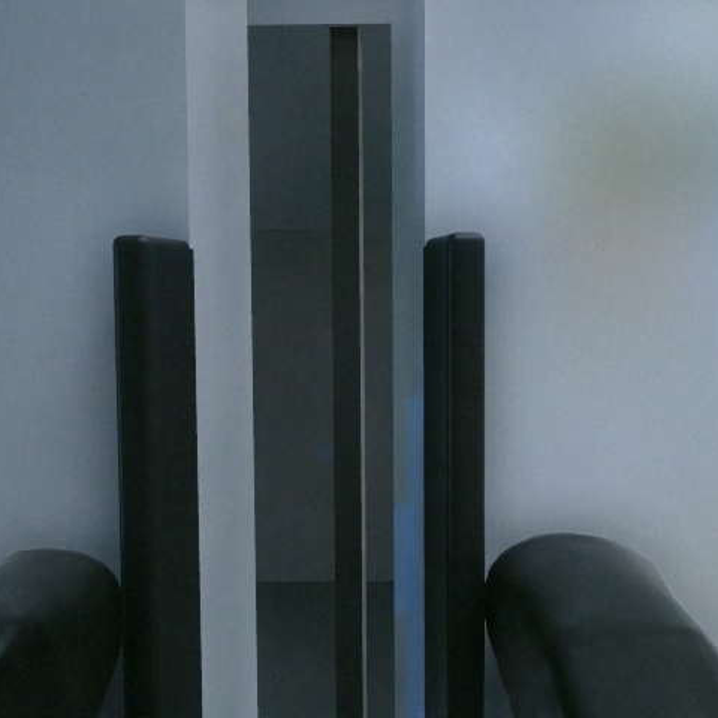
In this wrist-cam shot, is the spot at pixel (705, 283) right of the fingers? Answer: yes
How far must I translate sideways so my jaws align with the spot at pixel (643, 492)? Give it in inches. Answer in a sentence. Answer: Taken left-right from the claw, the spot at pixel (643, 492) is located 1.5 in to the right.
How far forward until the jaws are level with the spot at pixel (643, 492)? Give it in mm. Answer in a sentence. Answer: The remaining forward travel before the fingers are even with the spot at pixel (643, 492) is 8 mm.
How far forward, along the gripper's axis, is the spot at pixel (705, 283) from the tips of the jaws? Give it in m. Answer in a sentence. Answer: The spot at pixel (705, 283) lies ahead of the gripper tips, along the gripper axis, by 0.015 m.
